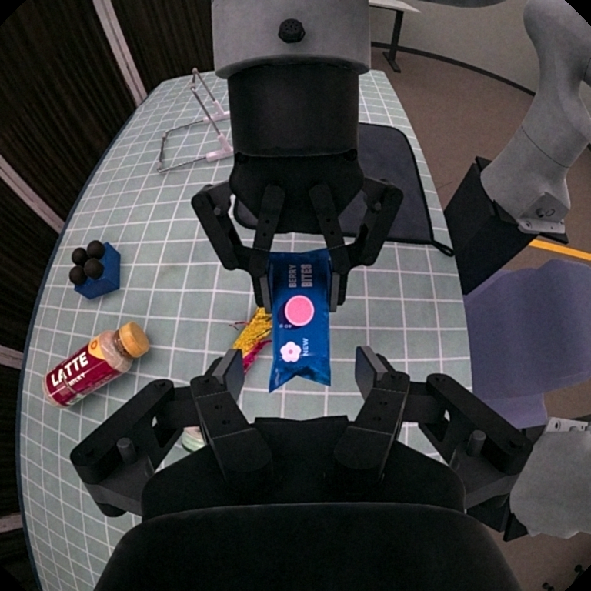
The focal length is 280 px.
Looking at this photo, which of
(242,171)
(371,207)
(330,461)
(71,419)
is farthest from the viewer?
(71,419)

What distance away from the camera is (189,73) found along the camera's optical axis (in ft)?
2.41

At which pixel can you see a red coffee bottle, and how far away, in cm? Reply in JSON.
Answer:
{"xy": [62, 393], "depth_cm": 23.9}

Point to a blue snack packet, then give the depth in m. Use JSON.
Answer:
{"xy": [292, 274], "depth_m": 0.218}

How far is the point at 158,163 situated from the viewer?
1.391 feet

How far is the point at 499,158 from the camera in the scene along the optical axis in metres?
0.35

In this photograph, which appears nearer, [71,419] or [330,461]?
[330,461]

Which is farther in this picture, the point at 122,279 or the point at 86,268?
the point at 122,279

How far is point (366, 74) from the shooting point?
1.866ft

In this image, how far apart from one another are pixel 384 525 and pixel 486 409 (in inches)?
3.06

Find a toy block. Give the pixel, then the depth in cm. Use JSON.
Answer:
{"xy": [105, 262], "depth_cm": 31.5}

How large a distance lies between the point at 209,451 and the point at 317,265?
175mm

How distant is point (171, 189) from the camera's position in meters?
0.41

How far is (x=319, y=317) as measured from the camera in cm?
20.0

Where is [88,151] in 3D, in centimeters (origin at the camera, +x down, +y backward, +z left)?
(-47.9, -64.5, 68.7)

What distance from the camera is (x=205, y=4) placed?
55.5 cm

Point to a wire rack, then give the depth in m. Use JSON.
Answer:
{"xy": [216, 155], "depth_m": 0.420}

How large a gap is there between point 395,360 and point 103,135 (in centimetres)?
102.5

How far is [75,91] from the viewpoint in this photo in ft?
1.51

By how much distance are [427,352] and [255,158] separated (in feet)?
0.92

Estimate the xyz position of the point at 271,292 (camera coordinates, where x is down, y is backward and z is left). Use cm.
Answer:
(-0.2, -20.6, 1.8)
